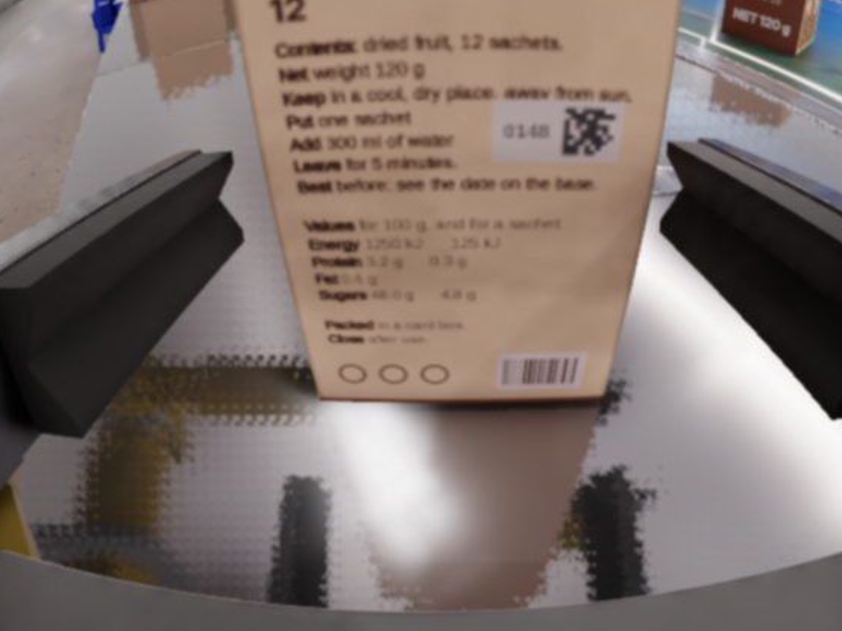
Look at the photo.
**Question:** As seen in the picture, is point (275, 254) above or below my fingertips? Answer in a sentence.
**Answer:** Point (275, 254) appears below the fingertips in the picture.

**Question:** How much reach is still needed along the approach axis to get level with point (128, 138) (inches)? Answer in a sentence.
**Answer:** Ignoring sideways offset, point (128, 138) is ahead of the fingertips along the gripper's axis by 6.5in.

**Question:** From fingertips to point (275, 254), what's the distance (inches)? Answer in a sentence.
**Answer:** The gap between the jaw tips and point (275, 254) is about 3.6in.

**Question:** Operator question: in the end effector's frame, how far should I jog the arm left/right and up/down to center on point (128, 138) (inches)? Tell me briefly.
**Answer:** It's 7.2in to the left and 0.6in down.

